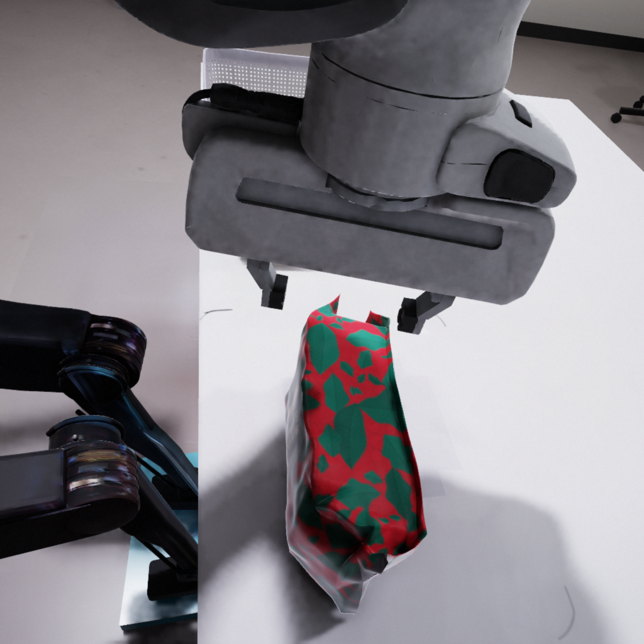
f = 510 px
[INFO] the point at column 271, row 531 vs the point at column 263, row 64 farther: the point at column 263, row 64
[INFO] camera depth of the point at column 466, row 112: 209 millimeters
[INFO] viewer distance to the point at column 288, row 18: 158 millimeters
[INFO] the point at column 233, row 517 range from camera: 391 millimeters
[INFO] more remote of the point at column 173, row 453 and the point at column 155, row 402: the point at column 155, row 402
[INFO] the point at column 155, row 402 → the point at column 263, row 64 length: 892 millimeters
